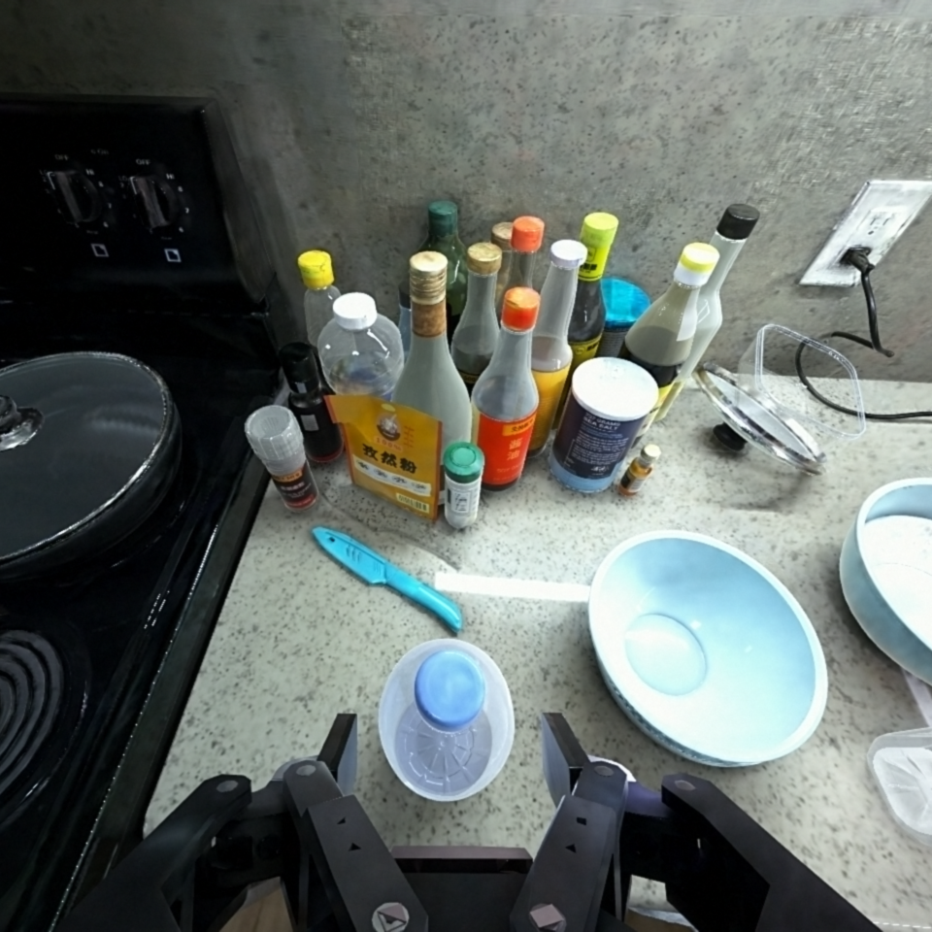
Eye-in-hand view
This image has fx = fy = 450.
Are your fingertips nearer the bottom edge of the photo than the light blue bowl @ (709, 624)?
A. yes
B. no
A
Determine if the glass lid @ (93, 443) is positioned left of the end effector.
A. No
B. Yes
B
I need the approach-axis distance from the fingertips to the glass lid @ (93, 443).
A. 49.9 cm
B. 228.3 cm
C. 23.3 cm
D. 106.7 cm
C
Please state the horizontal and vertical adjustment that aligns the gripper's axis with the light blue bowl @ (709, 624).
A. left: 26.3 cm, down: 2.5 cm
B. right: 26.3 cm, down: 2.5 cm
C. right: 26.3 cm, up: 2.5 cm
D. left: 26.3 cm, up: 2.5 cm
B
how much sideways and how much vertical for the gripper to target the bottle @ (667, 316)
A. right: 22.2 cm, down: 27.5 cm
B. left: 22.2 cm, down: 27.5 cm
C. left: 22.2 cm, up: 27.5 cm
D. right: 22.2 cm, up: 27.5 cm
D
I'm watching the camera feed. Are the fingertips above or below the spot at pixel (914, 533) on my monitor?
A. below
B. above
A
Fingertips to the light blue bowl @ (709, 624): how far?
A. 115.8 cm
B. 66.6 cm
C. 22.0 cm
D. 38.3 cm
D
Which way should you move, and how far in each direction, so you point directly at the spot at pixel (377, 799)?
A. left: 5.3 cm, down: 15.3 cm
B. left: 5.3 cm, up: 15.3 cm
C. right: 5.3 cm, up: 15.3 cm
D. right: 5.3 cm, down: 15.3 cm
A
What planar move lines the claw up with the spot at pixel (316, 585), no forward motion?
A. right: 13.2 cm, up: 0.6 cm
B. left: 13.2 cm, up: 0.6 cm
B
